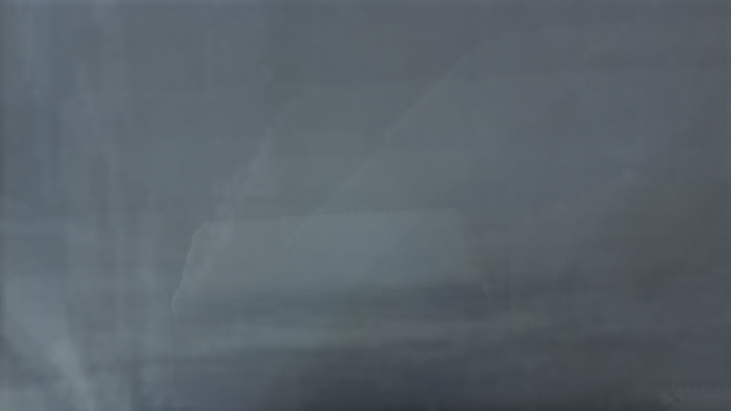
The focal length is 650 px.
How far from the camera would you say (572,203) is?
77mm

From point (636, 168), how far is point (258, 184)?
43mm

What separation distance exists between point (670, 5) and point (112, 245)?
66 millimetres

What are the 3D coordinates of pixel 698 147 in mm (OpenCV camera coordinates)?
(38, -7, 74)

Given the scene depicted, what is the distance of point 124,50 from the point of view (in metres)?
0.063

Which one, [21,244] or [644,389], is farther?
[644,389]

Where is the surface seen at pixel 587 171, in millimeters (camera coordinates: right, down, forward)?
(26, -4, 75)

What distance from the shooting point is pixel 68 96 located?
66 millimetres

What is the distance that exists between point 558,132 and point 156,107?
1.69 inches

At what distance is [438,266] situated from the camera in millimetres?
82

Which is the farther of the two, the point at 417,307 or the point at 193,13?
the point at 417,307

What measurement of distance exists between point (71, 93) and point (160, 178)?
0.013 m

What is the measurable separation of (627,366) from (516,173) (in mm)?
40

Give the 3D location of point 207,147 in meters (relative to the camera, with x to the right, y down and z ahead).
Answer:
(-0.017, -0.006, 0.070)

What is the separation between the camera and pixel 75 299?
0.081 metres

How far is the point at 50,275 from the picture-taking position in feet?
0.258

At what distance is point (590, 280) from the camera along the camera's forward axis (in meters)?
0.084

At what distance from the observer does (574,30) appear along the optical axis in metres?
0.065

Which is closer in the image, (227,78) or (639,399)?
(227,78)

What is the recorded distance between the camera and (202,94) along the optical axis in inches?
2.61

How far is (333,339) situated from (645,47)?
0.052m
